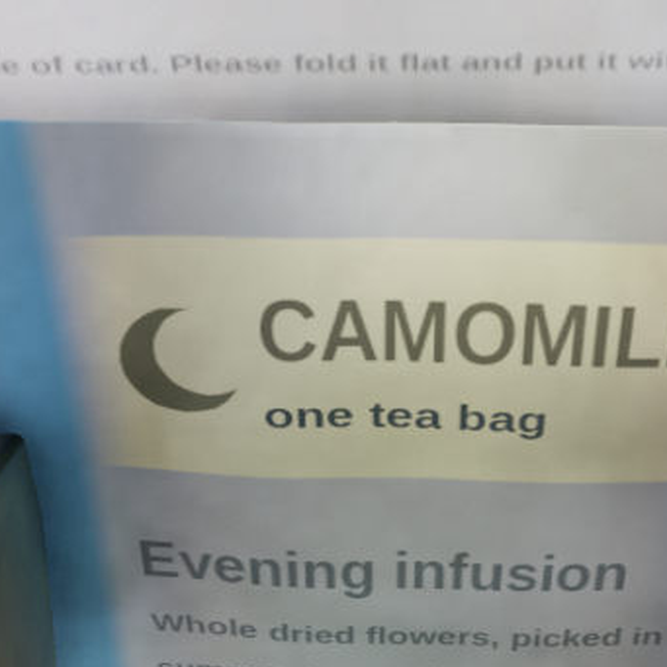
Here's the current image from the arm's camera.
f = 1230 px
### How far back is the point at (527, 591) relative to the point at (394, 173), as seen by the camera? Answer in centimetres. A rough figure will do. Don't use digits.
two centimetres

### Depth estimate for the tea sachet at (364, 472), please. Answer in centimetres. A rough figure will do. Don't use digits.
nine centimetres

### Would you say the point at (591, 194) is behind the point at (212, 660), depth-wise, from the camera's view?
no

### Depth reading at the point at (587, 196)? Answer in centimetres. A rough figure will do. Don't use digits.
seven centimetres

### What is the distance between the camera and the point at (223, 538)? Answer in centimetres. A rough figure will do. Don't use digits.
nine centimetres

